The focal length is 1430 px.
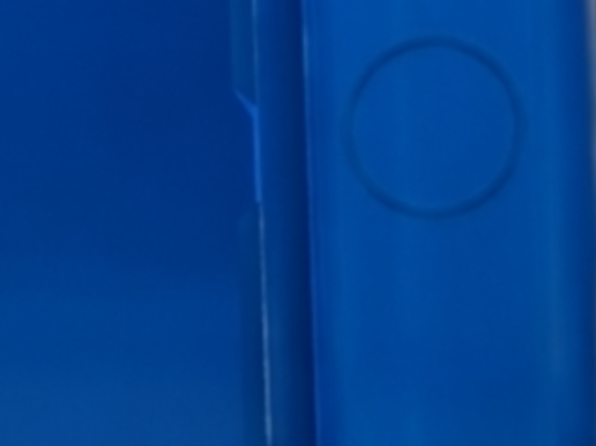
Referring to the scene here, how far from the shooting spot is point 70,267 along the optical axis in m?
0.298

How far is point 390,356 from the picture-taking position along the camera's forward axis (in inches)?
3.46

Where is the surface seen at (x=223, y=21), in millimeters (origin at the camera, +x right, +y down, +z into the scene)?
(-15, -41, 295)

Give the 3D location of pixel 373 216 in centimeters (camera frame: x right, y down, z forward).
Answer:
(0.5, 0.0, 8.8)

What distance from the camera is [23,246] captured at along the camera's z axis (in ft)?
0.984

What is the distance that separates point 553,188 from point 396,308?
12mm

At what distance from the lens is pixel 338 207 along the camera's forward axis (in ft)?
0.292

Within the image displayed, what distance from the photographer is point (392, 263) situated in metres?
0.088

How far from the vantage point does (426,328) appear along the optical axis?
0.088m

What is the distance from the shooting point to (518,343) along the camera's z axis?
0.087 m

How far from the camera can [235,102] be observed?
0.294 meters

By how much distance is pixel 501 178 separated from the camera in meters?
0.087

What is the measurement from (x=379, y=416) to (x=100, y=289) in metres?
0.215

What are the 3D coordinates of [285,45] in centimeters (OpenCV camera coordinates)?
(-0.1, -1.3, 10.2)
